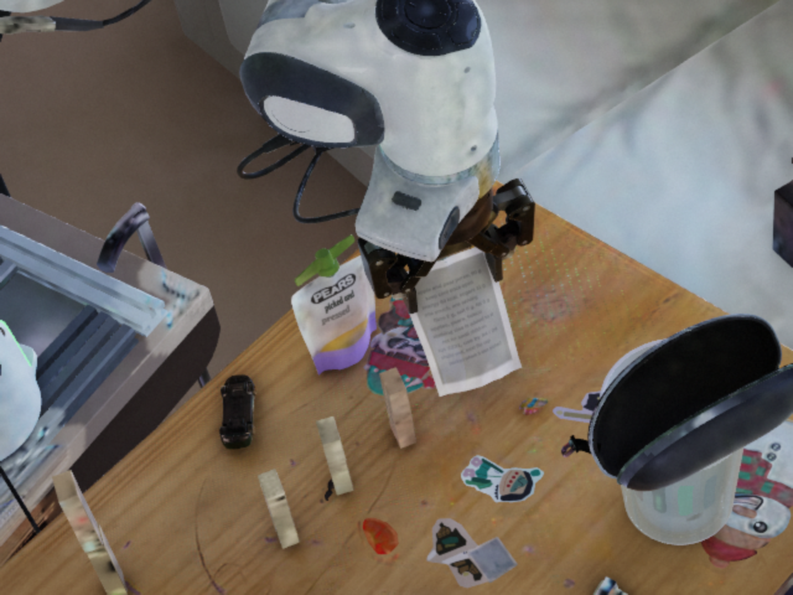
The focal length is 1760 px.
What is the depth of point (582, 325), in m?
1.538
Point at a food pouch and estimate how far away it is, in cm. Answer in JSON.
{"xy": [324, 327], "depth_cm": 149.9}
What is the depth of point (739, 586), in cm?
135.7
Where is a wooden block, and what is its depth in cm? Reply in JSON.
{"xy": [288, 536], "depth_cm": 141.9}
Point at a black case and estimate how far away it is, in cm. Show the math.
Position in the image: (722, 391)
Opposite edges: (646, 351), (708, 465)
Size in the image = √((708 - 646)² + (465 - 351)²) = 130 px
True size ≈ 9.3 cm
Depth = focal length × true size / size in the image = 1760 × 9.3 / 130 = 125.9 cm
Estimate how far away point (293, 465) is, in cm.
148.2
